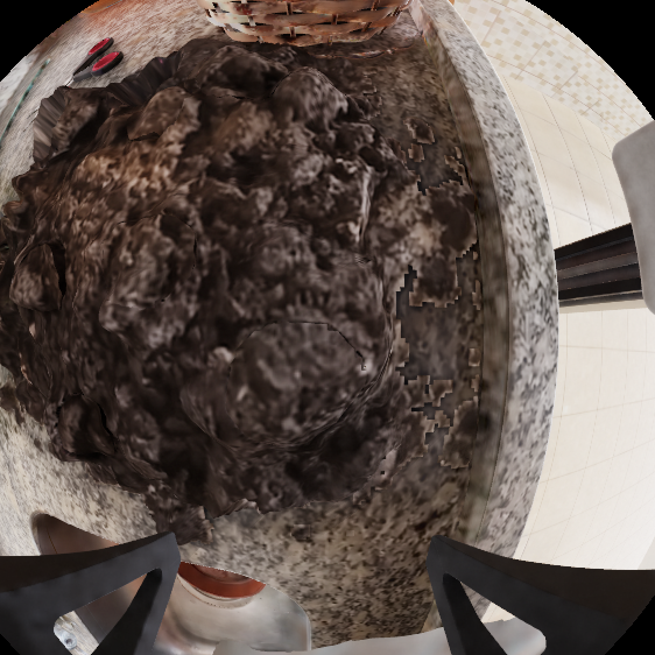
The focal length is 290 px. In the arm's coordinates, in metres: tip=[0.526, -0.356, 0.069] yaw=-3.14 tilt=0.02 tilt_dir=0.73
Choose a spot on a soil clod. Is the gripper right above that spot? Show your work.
Soil clod: pixel (270, 366)
Where the gripper would land: (305, 498)
Error right in the picture ≈ -0.009 m
Error up in the picture ≈ 0.065 m
Picture right, in the arm's axes = (cos(yaw), sin(yaw)) = (cos(-3.14), sin(-3.14)) = (-1.000, -0.002)
Picture up, in the arm's axes = (-sin(yaw), cos(yaw)) = (0.002, -1.000)
Move = error right × picture right + error up × picture up = -0.009 × (-1.000, -0.002) + 0.065 × (0.002, -1.000) = (0.009, -0.065) m
New position = tip + move = (0.526, -0.356) + (0.009, -0.065) = (0.535, -0.421) m
Length of the move = √(0.009² + (-0.065)²) = 0.066 m
Lined up (within 0.02 m)? 0.066 ≥ 0.02, so no
